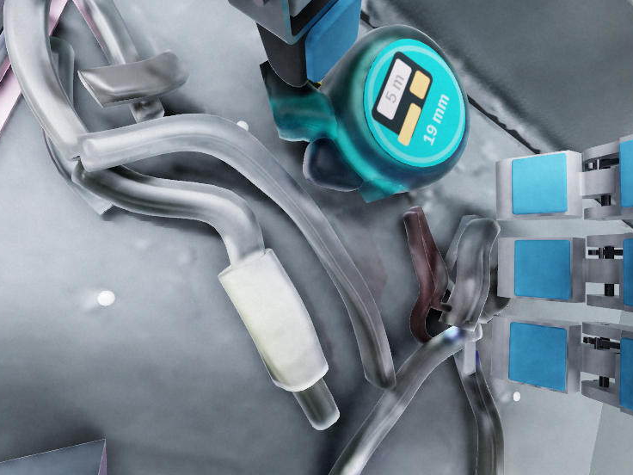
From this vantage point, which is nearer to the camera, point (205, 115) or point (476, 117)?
point (205, 115)

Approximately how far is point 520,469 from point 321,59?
24.8cm

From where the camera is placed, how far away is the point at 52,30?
126 mm

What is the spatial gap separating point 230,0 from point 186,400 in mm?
132

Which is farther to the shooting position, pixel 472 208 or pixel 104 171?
pixel 472 208

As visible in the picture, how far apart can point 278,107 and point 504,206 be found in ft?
0.321

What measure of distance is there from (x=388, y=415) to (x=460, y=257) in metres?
0.083

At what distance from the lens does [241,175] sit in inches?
6.00

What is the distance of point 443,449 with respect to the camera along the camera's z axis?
19.3 cm

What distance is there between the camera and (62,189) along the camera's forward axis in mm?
127

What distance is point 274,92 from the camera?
0.134 metres

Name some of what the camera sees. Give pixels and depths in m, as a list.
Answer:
- teal tape measure (390,86): 0.134 m

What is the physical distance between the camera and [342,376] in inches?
6.66

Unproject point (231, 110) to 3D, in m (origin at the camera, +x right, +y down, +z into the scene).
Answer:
(-0.034, -0.051, 0.152)

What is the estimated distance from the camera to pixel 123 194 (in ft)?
0.398

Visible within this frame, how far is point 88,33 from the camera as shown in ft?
0.431

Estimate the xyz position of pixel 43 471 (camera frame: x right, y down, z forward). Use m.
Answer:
(-0.081, 0.069, 0.110)

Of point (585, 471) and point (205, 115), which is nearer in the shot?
point (205, 115)
